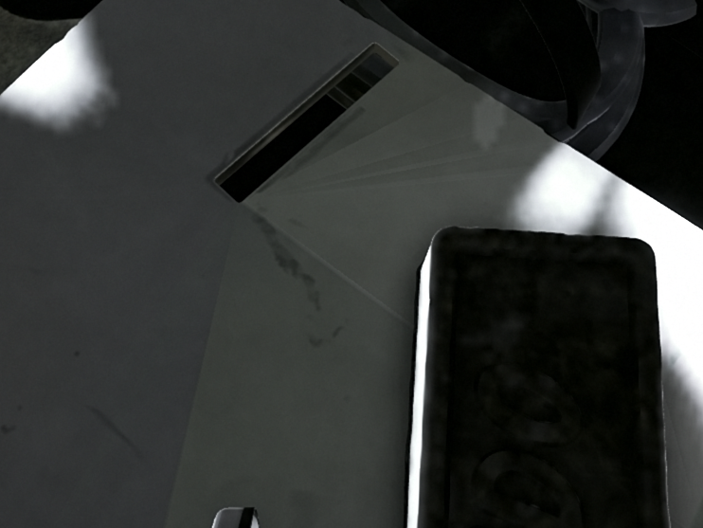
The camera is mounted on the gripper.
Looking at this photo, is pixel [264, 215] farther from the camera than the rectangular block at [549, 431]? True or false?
true
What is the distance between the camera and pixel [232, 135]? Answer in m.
Somewhere near 0.248 m.
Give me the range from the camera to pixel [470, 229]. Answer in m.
Somewhere near 0.205 m.
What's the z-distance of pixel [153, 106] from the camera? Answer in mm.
It's 252 mm away.
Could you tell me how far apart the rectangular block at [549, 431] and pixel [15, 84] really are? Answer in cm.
Somewhere around 17.0 cm.
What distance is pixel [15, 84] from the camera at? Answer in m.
That's 0.256 m.
